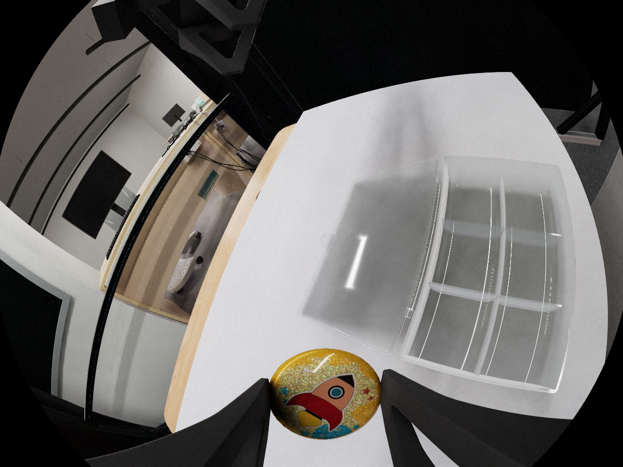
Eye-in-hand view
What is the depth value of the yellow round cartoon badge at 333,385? ~67mm
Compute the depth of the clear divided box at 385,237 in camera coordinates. ~194mm
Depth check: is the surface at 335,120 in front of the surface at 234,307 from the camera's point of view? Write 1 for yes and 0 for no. 0
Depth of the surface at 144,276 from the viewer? ~1010mm
